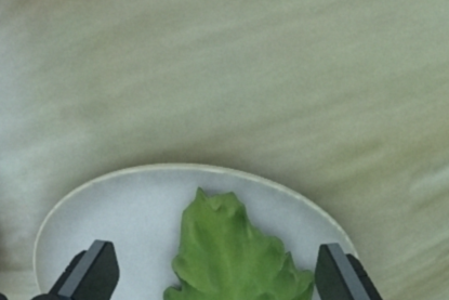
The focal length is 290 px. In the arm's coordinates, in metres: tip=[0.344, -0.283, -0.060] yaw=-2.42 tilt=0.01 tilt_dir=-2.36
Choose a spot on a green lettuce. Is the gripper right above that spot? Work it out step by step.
Green lettuce: pixel (228, 299)
Going straight down, the gripper lands at: (217, 214)
Offset right in the image ~ 0.006 m
Offset up in the image ~ -0.055 m
Image right, in the arm's axes = (cos(yaw), sin(yaw)) = (cos(-2.42), sin(-2.42)) = (-0.751, -0.661)
Image up, in the arm's axes = (-sin(yaw), cos(yaw)) = (0.661, -0.751)
Move = offset right * image right + offset up * image up = 0.006 * (-0.751, -0.661) + (-0.055) * (0.661, -0.751) = (-0.041, 0.037) m
Target = tip + move = (0.344, -0.283) + (-0.041, 0.037) = (0.303, -0.246) m
Distance to move = sqrt((-0.041)**2 + 0.037**2) = 0.055 m
Lined up (within 0.02 m)? 0.055 >= 0.02, so no
